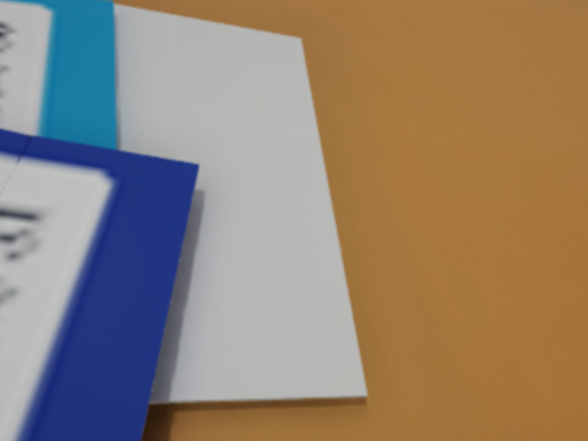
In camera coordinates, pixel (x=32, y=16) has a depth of 9.2 cm.
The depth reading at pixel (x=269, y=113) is 9.1 cm.
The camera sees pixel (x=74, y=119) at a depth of 7.7 cm.
